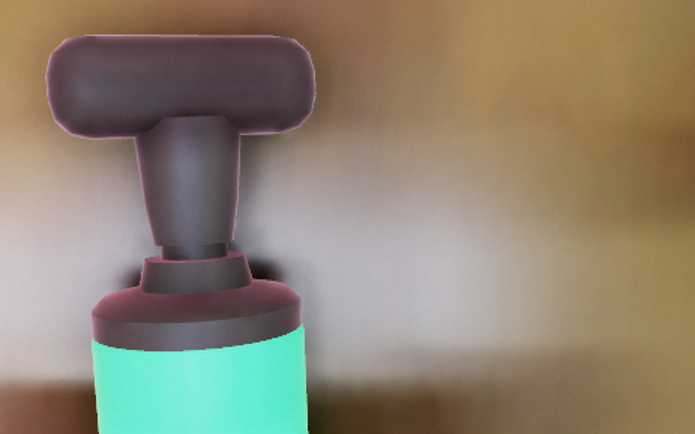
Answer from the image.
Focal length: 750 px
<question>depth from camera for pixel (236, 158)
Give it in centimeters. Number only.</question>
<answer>10.1</answer>
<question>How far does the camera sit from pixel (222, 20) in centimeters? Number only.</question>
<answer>11.7</answer>
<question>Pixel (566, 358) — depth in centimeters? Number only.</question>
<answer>12.7</answer>
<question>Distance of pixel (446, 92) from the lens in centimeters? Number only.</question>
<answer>12.2</answer>
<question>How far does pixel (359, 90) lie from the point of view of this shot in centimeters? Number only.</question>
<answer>12.0</answer>
